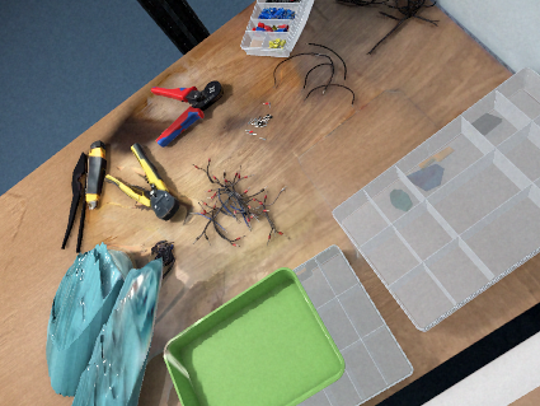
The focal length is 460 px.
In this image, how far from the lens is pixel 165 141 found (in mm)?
940

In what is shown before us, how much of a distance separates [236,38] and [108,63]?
1531mm

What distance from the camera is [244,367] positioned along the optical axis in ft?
2.24

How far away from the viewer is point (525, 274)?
0.62 metres

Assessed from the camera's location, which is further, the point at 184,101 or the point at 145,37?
the point at 145,37

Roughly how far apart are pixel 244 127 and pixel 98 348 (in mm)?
472

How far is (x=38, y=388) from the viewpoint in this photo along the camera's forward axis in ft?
2.83

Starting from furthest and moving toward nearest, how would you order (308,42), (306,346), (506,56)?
(308,42) > (506,56) > (306,346)

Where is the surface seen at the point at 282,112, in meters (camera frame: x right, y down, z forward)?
(0.024, -0.171, 0.875)

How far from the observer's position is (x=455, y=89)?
760mm

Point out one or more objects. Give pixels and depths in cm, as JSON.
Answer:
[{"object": "green tray", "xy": [264, 329], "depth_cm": 69.2}, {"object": "teal elongated mound", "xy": [98, 401], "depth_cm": 73.8}, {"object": "clear ferrule box", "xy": [254, 45], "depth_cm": 95.8}, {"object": "clear organizer box", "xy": [446, 218], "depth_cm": 63.8}]

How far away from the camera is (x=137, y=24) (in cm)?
231.3

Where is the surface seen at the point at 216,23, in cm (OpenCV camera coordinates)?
(-24.0, -80.9, 211.3)

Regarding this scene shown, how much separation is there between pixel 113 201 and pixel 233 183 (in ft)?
0.92

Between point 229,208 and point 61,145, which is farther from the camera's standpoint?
point 61,145

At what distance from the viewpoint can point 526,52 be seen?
672 millimetres

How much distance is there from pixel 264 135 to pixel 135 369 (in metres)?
0.47

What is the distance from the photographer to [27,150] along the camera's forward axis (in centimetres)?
229.3
